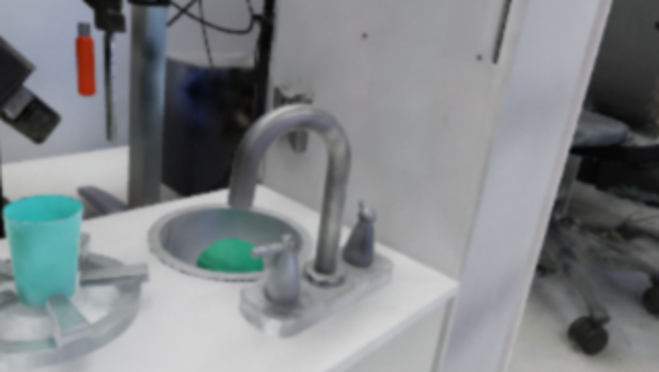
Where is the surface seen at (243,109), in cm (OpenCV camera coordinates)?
(-29.0, -25.5, 168.8)

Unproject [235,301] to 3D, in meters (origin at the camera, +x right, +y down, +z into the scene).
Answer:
(-0.078, 0.093, 0.422)

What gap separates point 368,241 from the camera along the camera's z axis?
0.469m

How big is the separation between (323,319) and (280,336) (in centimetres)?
4.3

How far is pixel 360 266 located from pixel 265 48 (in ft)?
1.885

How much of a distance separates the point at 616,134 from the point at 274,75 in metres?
0.952

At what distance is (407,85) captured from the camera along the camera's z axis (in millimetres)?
501

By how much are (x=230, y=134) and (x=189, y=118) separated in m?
0.150

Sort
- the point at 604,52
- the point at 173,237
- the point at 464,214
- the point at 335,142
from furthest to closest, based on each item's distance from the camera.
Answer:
the point at 604,52
the point at 173,237
the point at 464,214
the point at 335,142

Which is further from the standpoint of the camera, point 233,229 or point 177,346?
point 233,229

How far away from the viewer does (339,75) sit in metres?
0.554

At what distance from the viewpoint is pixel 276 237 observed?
0.582m

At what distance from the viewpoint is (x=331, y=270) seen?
438 millimetres

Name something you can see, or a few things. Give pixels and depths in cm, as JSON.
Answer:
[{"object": "teal cup", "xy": [44, 229], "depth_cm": 33.5}, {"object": "faucet handle", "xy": [360, 255], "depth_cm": 47.0}, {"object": "sink faucet", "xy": [257, 149], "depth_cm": 36.0}]

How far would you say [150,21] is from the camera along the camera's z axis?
123.2 centimetres

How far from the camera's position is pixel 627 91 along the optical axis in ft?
4.614

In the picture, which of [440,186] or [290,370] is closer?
[290,370]

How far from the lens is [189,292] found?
1.390ft
